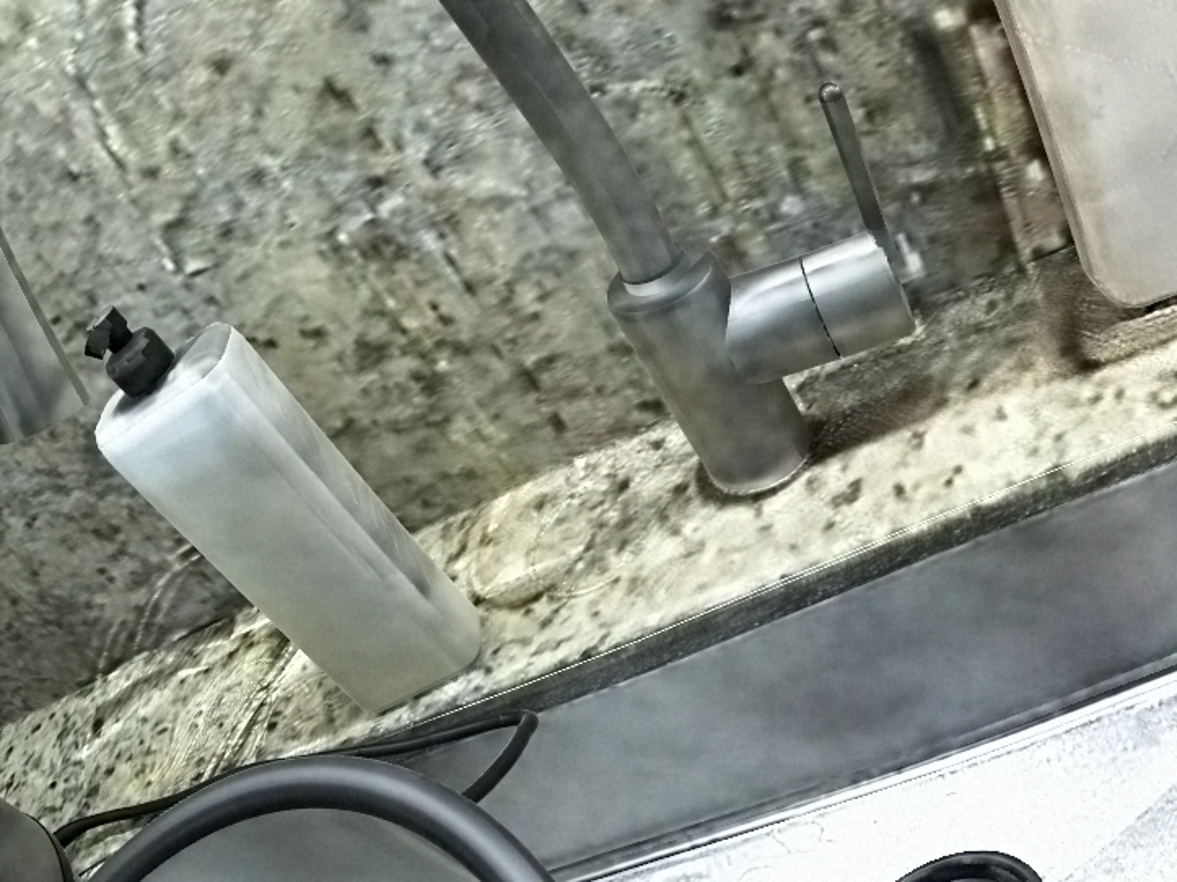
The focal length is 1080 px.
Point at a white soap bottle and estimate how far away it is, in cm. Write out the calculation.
Pixel: (318, 588)
Edges: (231, 583), (358, 474)
Size in pixels = sqrt((358 - 231)^2 + (583 - 474)^2) = 167 px
Physical size: about 6.6 cm
Distance = focal length * physical size / size in pixels = 1080 * 6.6 / 167 = 42.7 cm
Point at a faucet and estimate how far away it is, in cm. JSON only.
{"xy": [739, 363], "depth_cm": 40.5}
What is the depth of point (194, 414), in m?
0.355
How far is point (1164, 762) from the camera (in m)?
0.448
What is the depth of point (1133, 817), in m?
0.441
